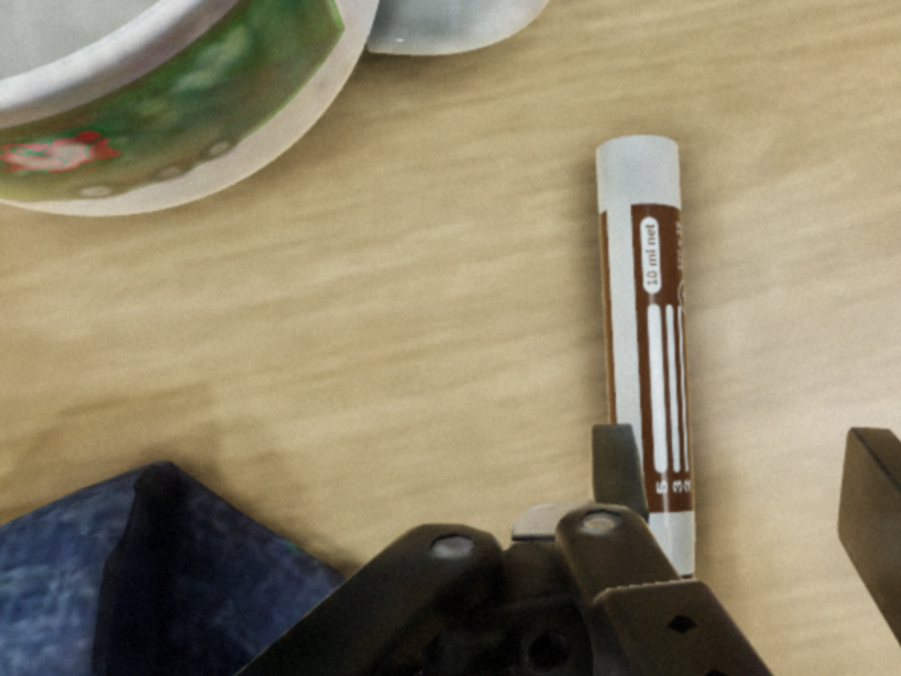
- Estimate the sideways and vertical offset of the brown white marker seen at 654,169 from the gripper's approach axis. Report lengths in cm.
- The gripper should go 1.2 cm left and 5.0 cm up.
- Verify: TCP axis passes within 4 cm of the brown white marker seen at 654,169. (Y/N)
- N
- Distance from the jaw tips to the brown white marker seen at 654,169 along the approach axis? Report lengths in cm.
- Around 4.6 cm to go.
